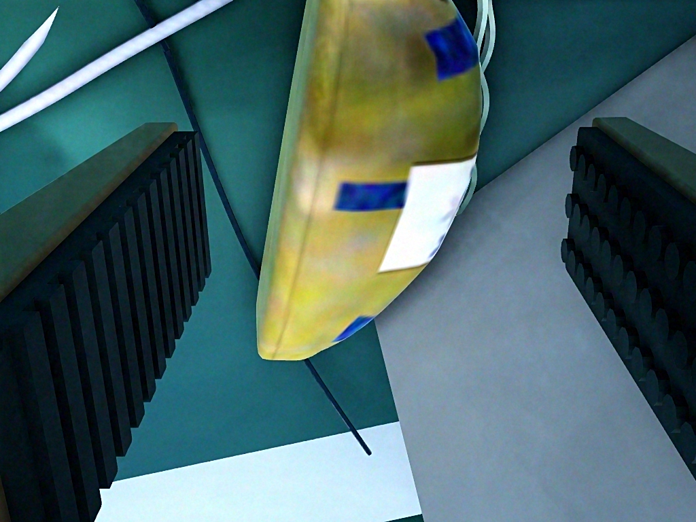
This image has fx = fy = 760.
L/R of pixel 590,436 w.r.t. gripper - Right
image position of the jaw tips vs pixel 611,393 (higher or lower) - Higher
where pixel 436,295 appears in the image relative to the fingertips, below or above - Below
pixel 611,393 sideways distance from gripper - 3.9 centimetres to the right
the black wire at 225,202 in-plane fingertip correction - 3.3 centimetres to the left, then 2.1 centimetres down
